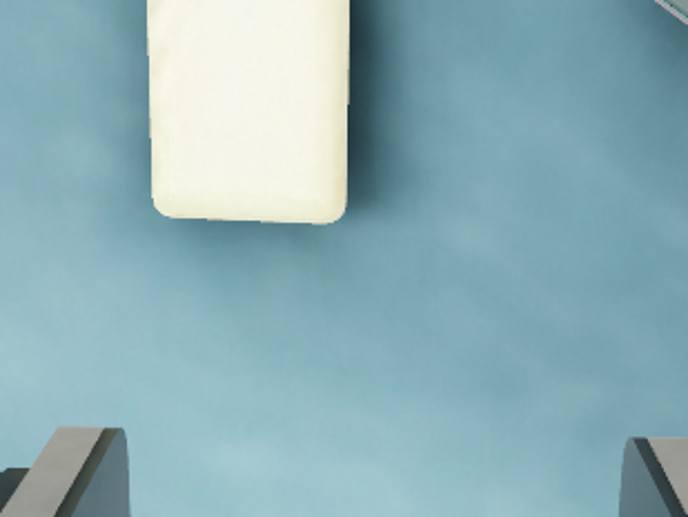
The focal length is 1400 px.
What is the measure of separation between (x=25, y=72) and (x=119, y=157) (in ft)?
0.057

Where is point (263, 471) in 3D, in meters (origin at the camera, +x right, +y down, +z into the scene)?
(-0.012, 0.033, 0.216)

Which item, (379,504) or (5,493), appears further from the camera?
(379,504)

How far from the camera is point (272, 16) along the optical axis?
0.181 metres

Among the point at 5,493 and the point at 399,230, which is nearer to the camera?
the point at 5,493

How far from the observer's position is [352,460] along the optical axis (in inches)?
8.46

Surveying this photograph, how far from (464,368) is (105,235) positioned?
0.186 ft

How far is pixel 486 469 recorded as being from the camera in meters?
0.215

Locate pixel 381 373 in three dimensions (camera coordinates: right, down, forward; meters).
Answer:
(0.006, 0.017, 0.211)

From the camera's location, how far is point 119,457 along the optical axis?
5.95 inches

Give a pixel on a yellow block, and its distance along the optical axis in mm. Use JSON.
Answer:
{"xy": [259, 45], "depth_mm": 182}

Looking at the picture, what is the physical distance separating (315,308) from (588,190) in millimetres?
44

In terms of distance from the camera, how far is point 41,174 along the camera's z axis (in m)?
0.205

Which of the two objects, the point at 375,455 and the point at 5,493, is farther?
the point at 375,455

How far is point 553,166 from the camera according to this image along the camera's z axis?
0.202m

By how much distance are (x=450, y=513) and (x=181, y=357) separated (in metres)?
0.048

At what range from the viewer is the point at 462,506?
21.6 centimetres

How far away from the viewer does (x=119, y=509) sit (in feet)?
0.497
